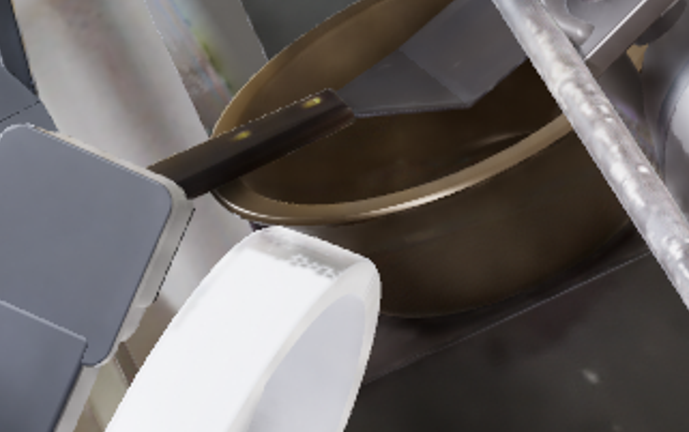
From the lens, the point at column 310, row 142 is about 2.15 m away.
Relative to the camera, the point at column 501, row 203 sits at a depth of 2.10 m.
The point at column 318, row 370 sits 1.74 m from the camera.
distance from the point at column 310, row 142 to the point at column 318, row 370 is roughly 0.42 m
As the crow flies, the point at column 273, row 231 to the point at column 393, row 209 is 0.41 m.
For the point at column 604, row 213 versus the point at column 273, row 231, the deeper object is the point at column 604, row 213.
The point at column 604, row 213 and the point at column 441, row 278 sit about 0.06 m from each other.
